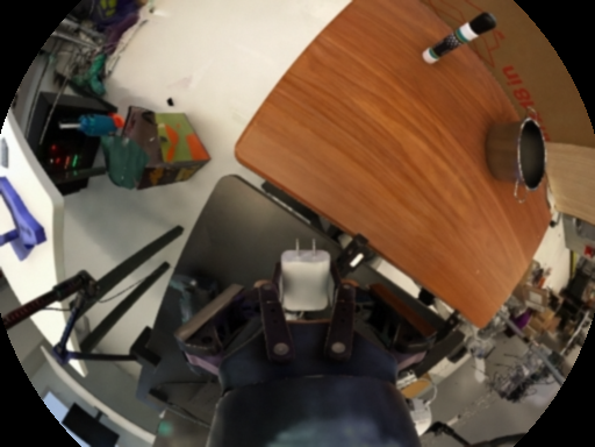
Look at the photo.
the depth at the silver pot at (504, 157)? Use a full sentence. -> The z-distance from the camera to the silver pot at (504, 157) is 6.8 in.
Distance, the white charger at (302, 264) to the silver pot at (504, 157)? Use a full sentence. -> The real-world distance between the white charger at (302, 264) and the silver pot at (504, 157) is approximately 11.3 in.
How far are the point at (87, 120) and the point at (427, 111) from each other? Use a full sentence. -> Going straight from the point at (87, 120) to the point at (427, 111) covers 55.3 in.
